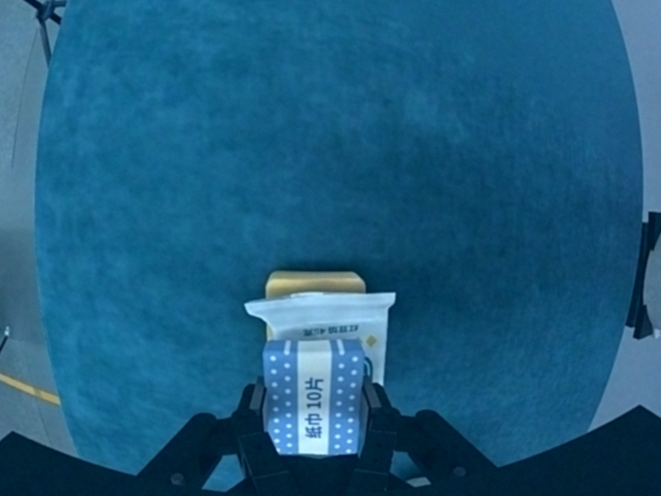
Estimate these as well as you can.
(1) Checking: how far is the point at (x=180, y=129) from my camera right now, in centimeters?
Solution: 22.2 cm
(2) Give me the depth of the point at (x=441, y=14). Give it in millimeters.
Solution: 229 mm
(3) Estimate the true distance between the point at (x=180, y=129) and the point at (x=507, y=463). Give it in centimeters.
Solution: 49.9 cm
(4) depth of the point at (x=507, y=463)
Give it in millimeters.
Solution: 297 mm
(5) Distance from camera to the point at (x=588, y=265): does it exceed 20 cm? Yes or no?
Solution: yes
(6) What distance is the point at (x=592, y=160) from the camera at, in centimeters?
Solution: 26.0 cm
